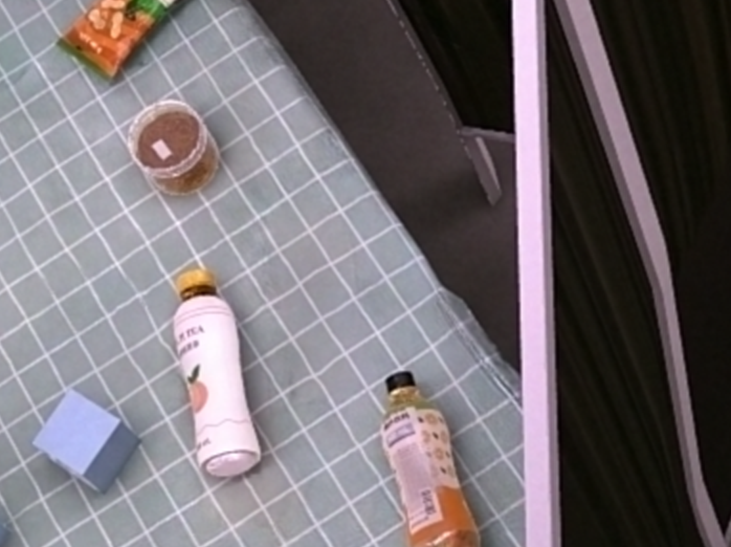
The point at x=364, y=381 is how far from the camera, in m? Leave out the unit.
2.41
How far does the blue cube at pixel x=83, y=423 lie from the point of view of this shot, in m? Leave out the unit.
2.39
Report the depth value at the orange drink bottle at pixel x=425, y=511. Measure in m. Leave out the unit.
2.27
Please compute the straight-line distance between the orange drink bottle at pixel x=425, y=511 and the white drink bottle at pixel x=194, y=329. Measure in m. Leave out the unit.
0.32
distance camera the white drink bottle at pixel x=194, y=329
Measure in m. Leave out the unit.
2.40
